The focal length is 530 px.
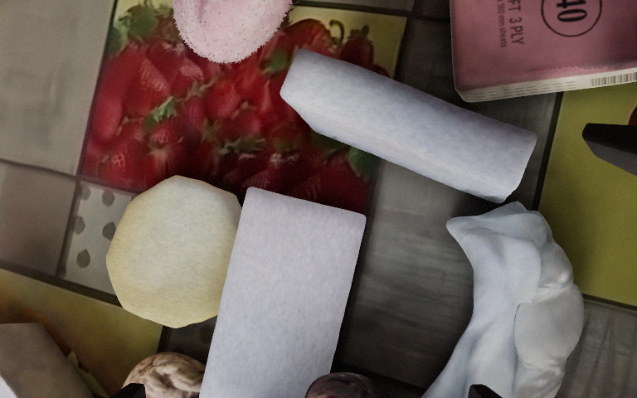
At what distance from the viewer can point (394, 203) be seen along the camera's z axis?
233mm

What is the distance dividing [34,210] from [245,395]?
0.162 m

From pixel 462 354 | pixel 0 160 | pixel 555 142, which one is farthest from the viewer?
pixel 0 160

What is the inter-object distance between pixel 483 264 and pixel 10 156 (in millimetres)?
257

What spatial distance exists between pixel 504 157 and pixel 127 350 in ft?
0.659

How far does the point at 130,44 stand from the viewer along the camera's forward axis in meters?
0.277

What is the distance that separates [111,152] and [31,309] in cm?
9.5

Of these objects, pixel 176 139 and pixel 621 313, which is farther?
pixel 176 139

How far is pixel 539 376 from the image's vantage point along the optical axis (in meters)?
0.189

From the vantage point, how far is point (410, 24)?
0.237m

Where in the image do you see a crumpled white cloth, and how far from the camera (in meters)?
(529, 311), 0.185 meters

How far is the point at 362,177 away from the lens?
237mm

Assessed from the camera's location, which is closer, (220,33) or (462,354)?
(462,354)

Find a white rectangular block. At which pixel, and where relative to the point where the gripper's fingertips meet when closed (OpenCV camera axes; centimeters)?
(279, 332), offset (-1.3, 1.1, 10.5)

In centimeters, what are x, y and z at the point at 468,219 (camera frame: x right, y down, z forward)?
(5.8, 0.8, 20.6)

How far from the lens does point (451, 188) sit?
22.7 centimetres

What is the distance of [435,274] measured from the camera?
225 millimetres

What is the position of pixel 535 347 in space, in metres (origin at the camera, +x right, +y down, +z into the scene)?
(0.075, 0.051, 0.183)

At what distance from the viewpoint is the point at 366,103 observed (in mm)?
185
